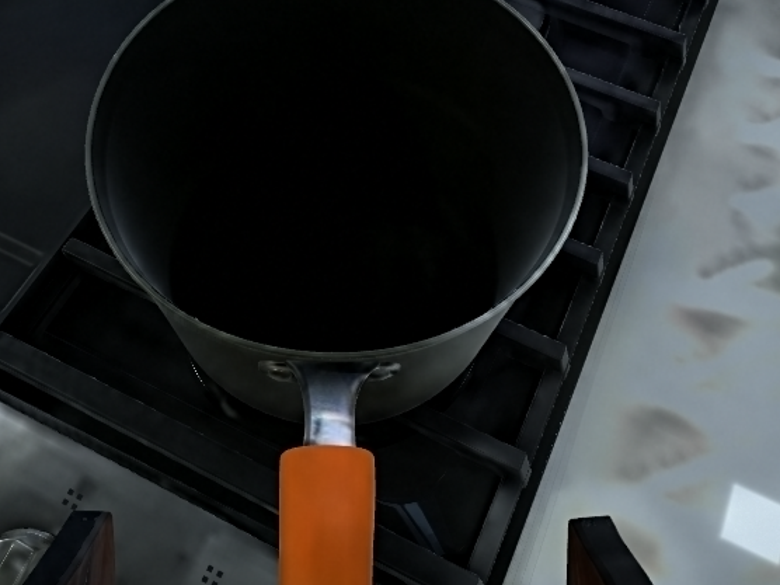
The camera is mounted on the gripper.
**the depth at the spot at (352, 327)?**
42.0 centimeters

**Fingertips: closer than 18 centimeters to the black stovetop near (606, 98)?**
no

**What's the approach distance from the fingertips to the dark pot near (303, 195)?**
29.1 centimeters

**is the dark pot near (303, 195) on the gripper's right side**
no

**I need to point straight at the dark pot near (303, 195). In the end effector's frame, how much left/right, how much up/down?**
left by 2.7 centimeters, then up by 3.2 centimeters

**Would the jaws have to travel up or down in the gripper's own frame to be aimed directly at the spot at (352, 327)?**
down

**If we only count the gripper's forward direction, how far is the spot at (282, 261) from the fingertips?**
26.6 centimeters

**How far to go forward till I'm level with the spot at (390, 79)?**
26.8 centimeters

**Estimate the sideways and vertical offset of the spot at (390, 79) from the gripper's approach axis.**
right by 1.9 centimeters, then up by 9.4 centimeters

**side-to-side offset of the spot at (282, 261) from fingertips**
left by 3.7 centimeters

